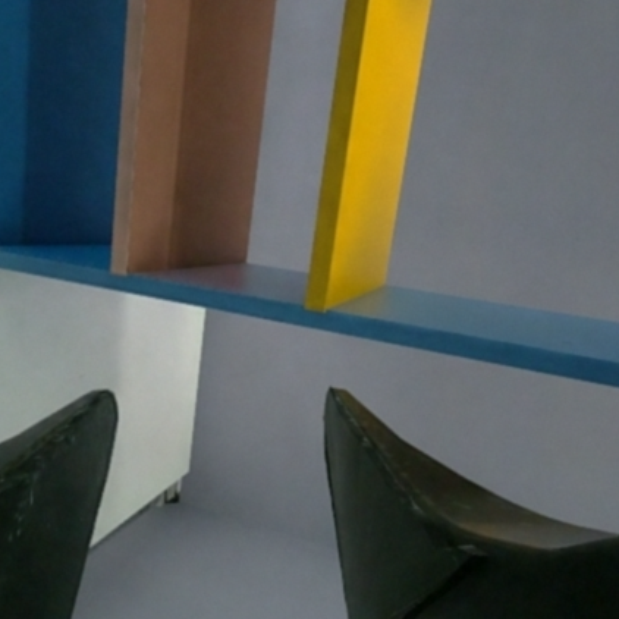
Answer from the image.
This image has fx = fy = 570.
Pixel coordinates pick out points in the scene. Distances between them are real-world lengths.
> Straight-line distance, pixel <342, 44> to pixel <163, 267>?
Approximately 18.8 centimetres.
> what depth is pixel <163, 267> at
Approximately 40.2 centimetres.
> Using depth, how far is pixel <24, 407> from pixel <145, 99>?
Approximately 29.7 centimetres.
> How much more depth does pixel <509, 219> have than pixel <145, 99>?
Approximately 35.0 centimetres.
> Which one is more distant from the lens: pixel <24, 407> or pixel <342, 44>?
Pixel <24, 407>.
